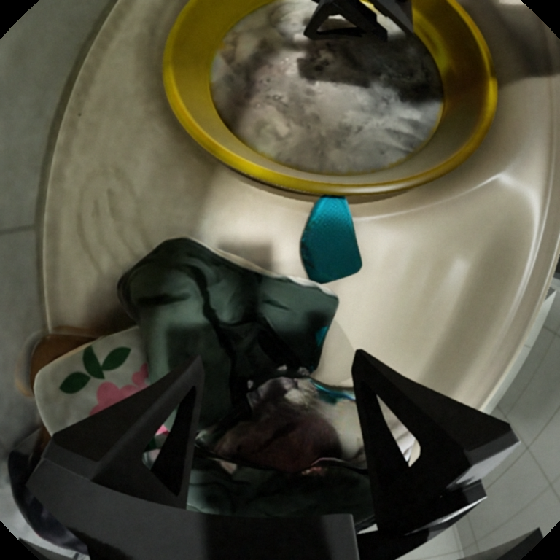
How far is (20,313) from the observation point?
0.576 ft

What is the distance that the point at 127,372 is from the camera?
178mm

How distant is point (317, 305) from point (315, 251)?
4.5cm

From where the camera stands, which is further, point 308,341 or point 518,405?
point 518,405

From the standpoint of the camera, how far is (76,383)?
153mm

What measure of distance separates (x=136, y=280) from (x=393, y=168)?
0.265m

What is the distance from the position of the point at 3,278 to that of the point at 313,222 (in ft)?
1.030

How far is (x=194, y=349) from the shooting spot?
16.7 cm

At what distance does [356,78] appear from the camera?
0.688 ft

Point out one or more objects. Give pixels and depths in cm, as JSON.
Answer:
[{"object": "dark green garment", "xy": [249, 336], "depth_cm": 20.3}]

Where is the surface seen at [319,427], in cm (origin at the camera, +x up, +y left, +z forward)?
(-12.1, -3.2, 18.3)

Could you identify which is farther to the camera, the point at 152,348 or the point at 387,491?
the point at 152,348

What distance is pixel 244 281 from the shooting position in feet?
0.680

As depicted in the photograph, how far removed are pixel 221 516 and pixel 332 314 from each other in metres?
0.197

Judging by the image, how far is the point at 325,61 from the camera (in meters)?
0.208

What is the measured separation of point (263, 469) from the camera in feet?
0.495

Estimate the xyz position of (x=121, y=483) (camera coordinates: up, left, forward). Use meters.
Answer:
(-0.048, 0.038, 0.038)

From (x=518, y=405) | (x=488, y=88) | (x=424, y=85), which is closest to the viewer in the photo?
(x=488, y=88)
